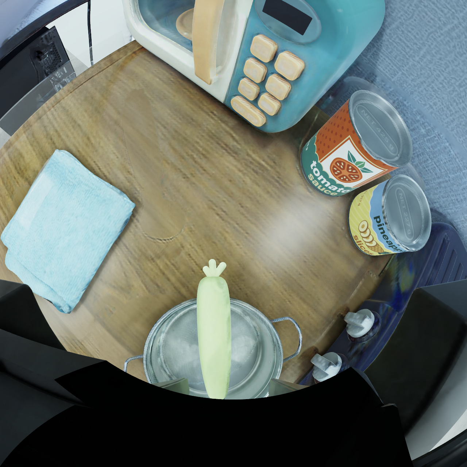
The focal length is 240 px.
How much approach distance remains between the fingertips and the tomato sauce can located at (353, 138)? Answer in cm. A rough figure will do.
Approx. 6 cm.
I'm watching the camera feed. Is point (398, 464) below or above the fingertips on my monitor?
Below.
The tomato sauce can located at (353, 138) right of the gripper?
Yes.
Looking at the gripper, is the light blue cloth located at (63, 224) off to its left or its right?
Left.
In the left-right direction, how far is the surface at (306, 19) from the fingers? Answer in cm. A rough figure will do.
Right: 4 cm.
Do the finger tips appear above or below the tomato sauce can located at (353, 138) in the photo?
Below.
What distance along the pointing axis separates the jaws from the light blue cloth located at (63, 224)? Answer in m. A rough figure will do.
Approx. 0.08 m.
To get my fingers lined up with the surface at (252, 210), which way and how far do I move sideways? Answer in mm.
Right: 19 mm.
